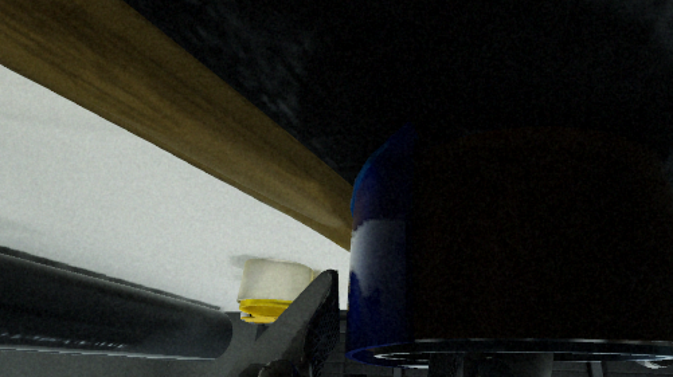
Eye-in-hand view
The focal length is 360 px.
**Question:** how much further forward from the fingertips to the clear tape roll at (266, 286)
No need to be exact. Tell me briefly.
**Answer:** Something like 18cm.

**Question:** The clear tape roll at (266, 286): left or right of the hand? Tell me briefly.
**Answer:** Pretty sure it's left.

